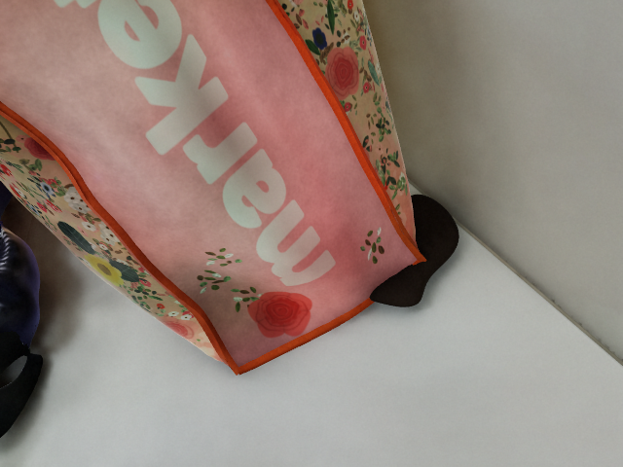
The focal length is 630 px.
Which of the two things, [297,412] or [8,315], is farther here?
[8,315]

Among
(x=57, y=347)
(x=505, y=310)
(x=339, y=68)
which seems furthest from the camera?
(x=57, y=347)

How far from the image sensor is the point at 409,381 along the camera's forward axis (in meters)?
0.502

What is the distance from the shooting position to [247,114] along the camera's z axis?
1.379 ft

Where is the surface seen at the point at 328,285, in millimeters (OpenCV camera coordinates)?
(14, 42, 511)

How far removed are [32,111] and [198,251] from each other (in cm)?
14.6

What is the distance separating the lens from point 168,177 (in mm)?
398

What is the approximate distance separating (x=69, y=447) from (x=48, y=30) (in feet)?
1.099

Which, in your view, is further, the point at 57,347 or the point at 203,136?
the point at 57,347

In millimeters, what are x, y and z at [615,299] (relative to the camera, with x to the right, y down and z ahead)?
(224, 48, 465)

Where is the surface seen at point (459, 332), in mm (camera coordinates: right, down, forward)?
(124, 82, 525)

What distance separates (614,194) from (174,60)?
0.292 metres

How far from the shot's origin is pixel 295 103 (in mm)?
442

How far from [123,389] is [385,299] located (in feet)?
0.776

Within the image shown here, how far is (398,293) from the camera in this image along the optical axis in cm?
53.6

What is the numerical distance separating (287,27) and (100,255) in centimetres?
21.5

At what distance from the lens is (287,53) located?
430 mm

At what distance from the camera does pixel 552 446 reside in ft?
1.488

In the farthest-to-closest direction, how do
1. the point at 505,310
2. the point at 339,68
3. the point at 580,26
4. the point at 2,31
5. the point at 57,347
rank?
the point at 57,347
the point at 505,310
the point at 339,68
the point at 580,26
the point at 2,31

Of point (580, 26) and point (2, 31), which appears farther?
point (580, 26)

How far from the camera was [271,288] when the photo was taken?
51.0 centimetres

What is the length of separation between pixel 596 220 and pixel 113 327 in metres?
0.417

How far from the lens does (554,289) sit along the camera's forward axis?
52.9 centimetres
